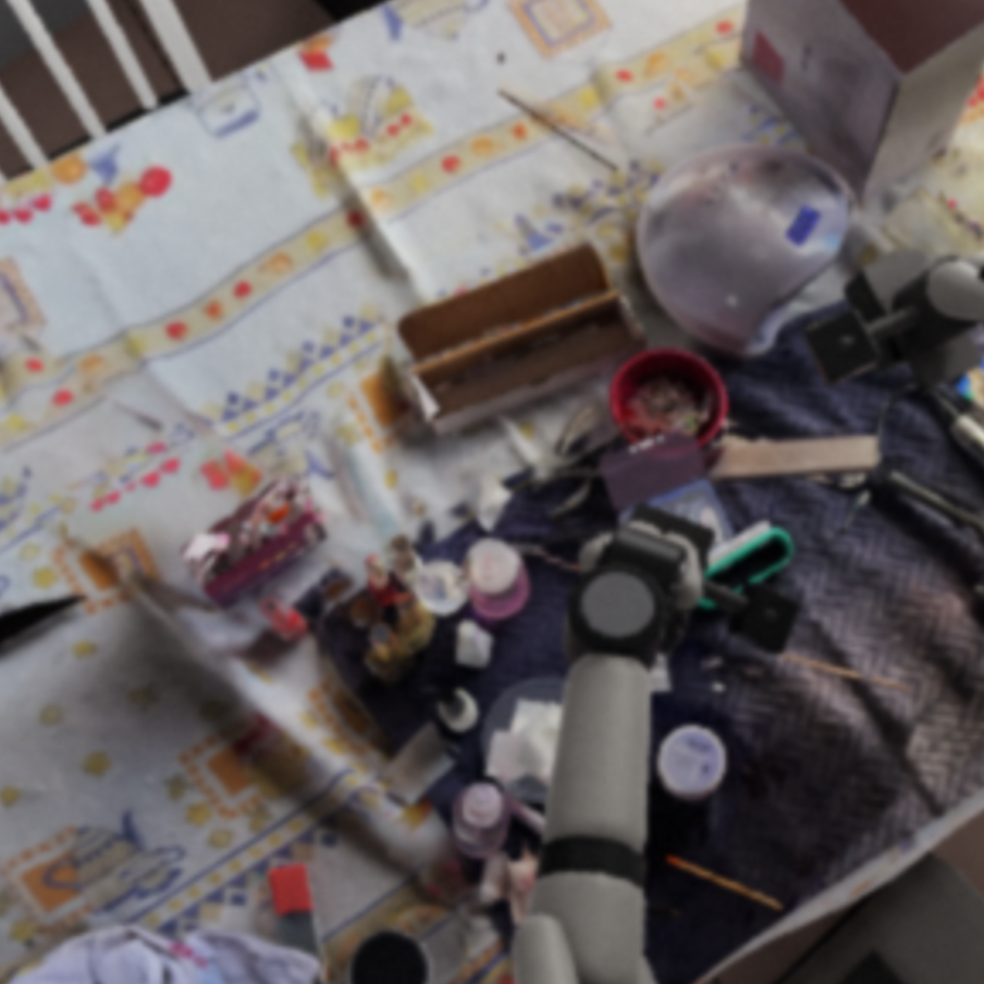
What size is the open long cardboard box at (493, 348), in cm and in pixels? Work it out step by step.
True size ~ 19.8 cm
Endpoints: (411, 381), (622, 298)
Apparent size = sqrt((622 - 411)**2 + (381 - 298)**2) = 227 px
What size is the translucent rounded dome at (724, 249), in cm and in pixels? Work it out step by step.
True size ~ 18.3 cm
Endpoints: (675, 319), (796, 150)
Apparent size = sqrt((796 - 675)**2 + (319 - 150)**2) = 208 px
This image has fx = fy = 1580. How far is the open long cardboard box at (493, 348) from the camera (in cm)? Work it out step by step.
Distance from the camera = focal length * true size / apparent size = 1580 * 19.8 / 227 = 137.8 cm
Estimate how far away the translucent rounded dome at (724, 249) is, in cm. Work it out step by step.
Distance from the camera = focal length * true size / apparent size = 1580 * 18.3 / 208 = 139.0 cm
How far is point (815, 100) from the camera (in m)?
1.429
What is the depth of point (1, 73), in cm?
241.9
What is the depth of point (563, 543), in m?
1.339
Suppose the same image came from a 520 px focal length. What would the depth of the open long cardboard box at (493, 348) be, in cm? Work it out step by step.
Distance from the camera = focal length * true size / apparent size = 520 * 19.8 / 227 = 45.4 cm
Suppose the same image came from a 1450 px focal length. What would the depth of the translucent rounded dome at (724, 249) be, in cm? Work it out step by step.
Distance from the camera = focal length * true size / apparent size = 1450 * 18.3 / 208 = 127.6 cm
